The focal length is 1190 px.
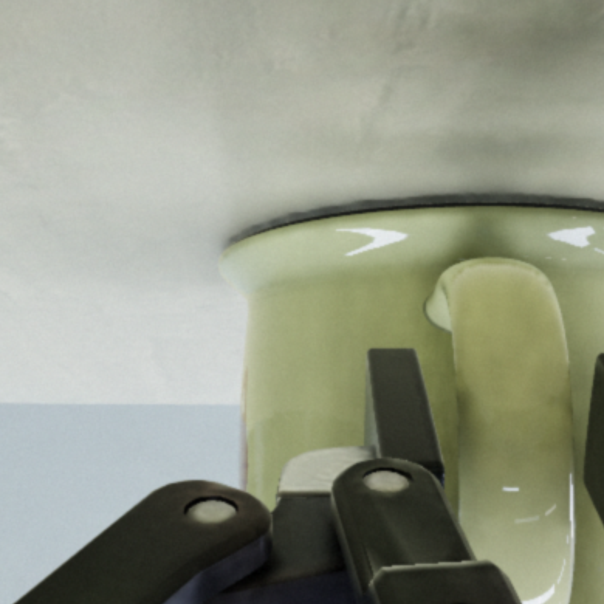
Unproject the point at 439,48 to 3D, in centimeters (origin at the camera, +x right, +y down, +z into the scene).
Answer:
(1.5, -2.9, 13.4)

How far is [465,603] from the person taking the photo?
0.10m

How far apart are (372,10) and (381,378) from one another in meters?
0.05

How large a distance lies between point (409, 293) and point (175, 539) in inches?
3.69

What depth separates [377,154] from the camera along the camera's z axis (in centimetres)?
17.4

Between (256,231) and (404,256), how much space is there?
0.03 metres

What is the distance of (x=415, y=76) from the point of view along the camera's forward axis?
14.3 cm

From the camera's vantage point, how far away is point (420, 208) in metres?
0.20

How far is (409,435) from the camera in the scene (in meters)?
0.14

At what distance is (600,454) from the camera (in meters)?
0.17

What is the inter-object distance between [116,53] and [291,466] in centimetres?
5.2

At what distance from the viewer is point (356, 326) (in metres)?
0.20

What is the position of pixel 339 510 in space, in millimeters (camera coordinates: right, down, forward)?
(4, 21, 122)

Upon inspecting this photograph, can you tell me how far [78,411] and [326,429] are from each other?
54.88 inches

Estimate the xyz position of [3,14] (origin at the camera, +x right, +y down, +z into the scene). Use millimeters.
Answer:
(-31, -30, 125)

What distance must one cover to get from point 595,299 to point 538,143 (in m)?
0.04

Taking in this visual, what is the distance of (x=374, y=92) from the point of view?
148mm

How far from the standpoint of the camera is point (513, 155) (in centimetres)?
17.4
